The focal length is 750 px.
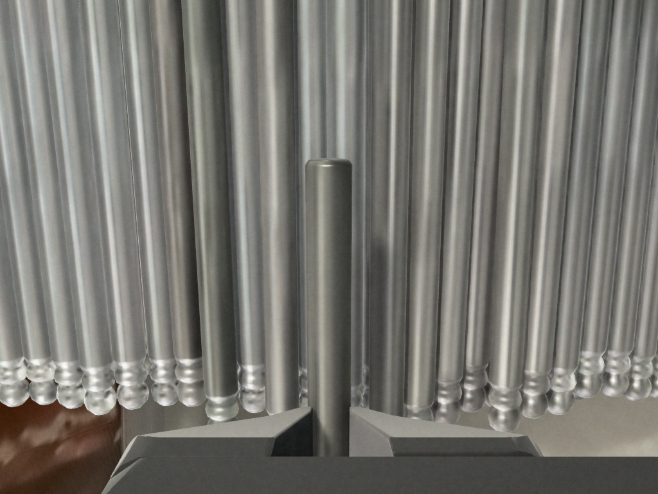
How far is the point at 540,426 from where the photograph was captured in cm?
30.5

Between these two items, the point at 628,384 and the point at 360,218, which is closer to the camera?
the point at 360,218

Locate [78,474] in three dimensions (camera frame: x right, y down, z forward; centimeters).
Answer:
(-12.2, 11.1, 36.7)

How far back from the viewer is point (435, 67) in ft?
0.614

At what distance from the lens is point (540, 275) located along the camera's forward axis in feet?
0.675

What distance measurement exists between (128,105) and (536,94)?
0.354 ft

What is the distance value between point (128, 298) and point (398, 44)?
100mm

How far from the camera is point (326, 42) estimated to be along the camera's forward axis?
19.0 centimetres

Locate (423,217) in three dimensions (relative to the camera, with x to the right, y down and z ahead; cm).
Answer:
(2.4, -0.8, 19.5)

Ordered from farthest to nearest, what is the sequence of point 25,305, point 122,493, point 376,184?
point 25,305
point 376,184
point 122,493

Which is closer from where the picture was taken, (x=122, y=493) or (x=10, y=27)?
(x=122, y=493)

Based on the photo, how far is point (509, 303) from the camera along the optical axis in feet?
0.671

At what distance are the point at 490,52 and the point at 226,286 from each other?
9.2cm

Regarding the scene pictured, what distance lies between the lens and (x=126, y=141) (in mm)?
204

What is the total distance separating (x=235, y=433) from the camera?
100mm

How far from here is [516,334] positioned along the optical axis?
206 millimetres
